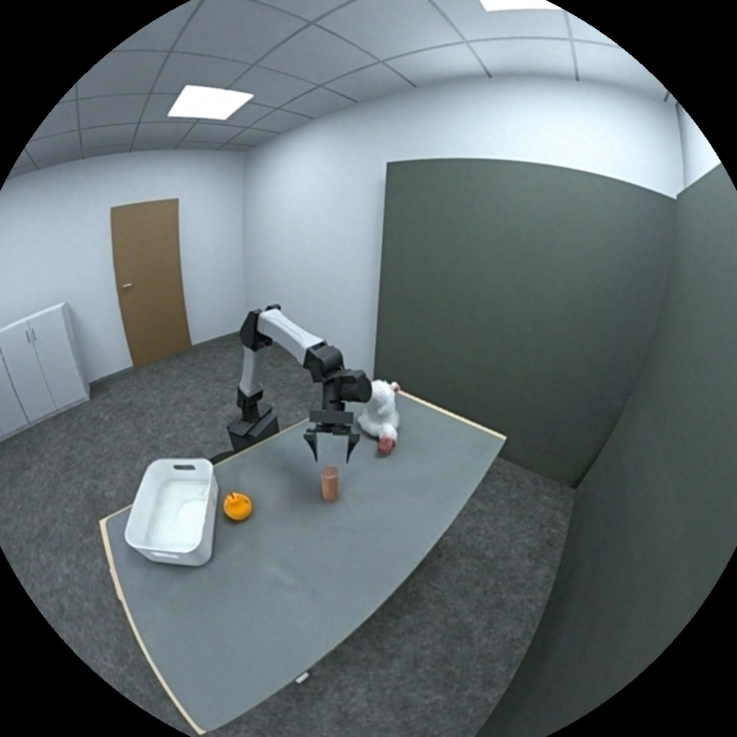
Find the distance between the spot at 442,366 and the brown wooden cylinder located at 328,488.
59.3 inches

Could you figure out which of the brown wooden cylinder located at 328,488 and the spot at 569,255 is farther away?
The spot at 569,255

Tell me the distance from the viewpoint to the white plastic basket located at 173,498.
23.7 inches

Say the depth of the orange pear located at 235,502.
22.1 inches

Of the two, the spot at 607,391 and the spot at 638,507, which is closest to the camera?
The spot at 638,507

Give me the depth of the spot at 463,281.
66.0 inches

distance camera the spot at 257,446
33.4 inches

